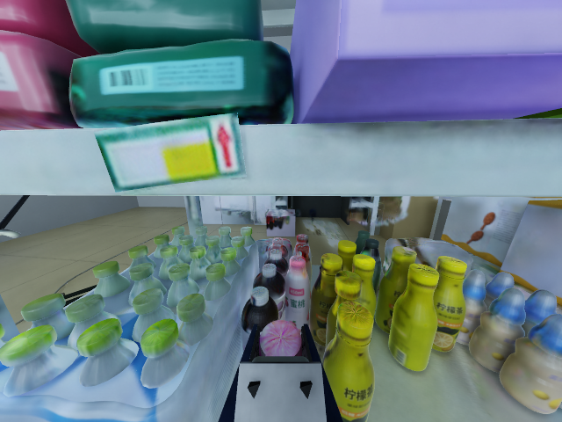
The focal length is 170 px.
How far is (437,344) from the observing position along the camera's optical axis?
355 mm

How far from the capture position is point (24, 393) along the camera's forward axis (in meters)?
0.15

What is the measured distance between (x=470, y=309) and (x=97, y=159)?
631 millimetres

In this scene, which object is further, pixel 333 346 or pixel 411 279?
pixel 411 279

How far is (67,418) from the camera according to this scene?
5.53 inches

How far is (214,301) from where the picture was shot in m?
0.26

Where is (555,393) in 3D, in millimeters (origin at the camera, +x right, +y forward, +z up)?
(420, 253, -279)

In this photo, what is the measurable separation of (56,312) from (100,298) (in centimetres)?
5.9

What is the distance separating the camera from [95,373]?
16.1 cm

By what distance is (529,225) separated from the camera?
37.4 cm

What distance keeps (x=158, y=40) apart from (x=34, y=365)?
314mm

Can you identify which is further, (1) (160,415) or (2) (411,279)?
(2) (411,279)

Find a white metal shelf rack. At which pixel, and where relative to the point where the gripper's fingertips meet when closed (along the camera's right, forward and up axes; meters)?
(494,170), offset (0.138, -0.042, 0.142)

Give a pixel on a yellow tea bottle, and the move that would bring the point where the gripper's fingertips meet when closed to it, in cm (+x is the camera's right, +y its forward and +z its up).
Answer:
(414, 339), offset (25.1, 16.1, -12.4)

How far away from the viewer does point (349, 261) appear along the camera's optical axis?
0.41m

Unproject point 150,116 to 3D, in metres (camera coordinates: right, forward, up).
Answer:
(-0.089, 0.113, 0.064)

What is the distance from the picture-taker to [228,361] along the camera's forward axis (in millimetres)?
252

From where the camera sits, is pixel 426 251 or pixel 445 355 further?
pixel 426 251

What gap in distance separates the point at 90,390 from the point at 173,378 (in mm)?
73
